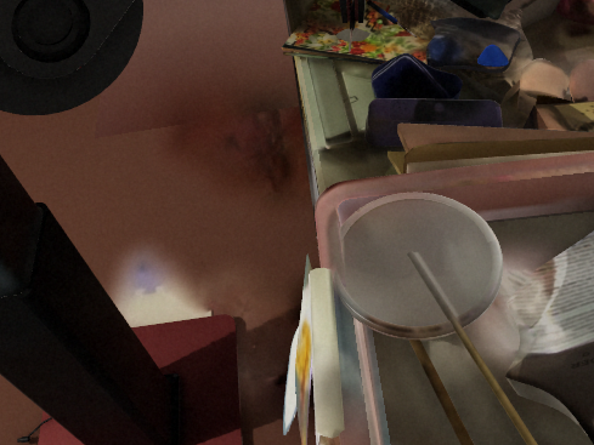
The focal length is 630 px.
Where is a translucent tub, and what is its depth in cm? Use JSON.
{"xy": [377, 283], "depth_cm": 30.9}
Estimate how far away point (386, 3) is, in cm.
65.7
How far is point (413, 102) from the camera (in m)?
0.536
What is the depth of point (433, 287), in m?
0.299
